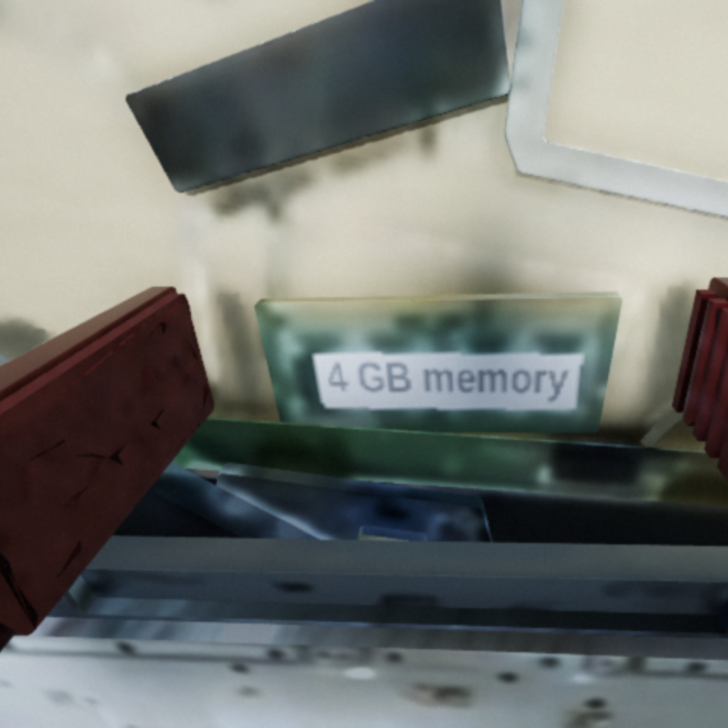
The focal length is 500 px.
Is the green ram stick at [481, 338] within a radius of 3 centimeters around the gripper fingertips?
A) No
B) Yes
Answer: B
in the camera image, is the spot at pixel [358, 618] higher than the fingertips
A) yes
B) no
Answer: B
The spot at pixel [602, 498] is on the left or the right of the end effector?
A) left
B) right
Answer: B
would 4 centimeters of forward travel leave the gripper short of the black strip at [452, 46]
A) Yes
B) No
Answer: B
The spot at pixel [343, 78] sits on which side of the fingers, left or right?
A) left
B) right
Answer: A
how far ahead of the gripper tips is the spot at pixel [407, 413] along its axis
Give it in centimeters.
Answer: 1.4 centimeters.
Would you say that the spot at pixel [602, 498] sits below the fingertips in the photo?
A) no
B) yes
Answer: B
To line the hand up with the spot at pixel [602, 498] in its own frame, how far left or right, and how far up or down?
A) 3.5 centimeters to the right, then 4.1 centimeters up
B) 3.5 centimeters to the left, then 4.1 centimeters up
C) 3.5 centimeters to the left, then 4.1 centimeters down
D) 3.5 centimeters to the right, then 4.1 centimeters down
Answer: D
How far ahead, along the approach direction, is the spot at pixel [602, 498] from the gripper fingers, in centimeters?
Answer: 1.3 centimeters.
